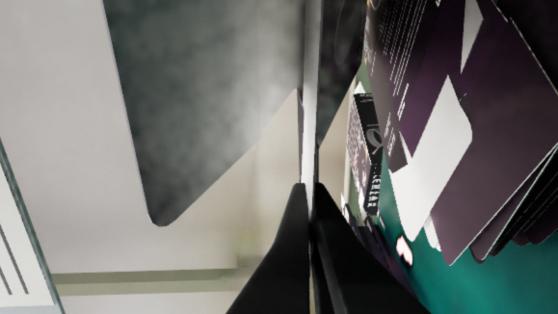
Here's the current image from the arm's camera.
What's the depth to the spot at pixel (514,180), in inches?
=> About 5.0 in
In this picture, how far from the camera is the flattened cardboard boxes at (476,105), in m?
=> About 0.147 m
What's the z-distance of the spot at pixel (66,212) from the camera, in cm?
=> About 107.3 cm
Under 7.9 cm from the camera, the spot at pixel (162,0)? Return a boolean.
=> True
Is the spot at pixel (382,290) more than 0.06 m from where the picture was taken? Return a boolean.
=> True
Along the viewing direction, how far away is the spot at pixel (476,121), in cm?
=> About 14.8 cm
